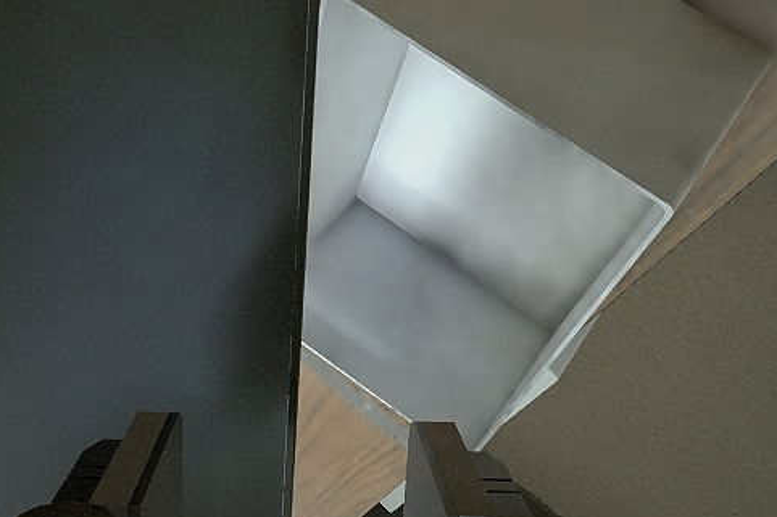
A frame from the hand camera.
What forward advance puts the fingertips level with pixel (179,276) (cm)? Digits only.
2.0
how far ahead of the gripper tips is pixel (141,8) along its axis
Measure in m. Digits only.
0.019
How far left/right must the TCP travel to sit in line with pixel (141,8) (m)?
left: 0.024
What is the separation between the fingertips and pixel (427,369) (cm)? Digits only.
23.6
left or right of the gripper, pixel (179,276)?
left
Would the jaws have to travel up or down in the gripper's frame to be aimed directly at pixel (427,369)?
down
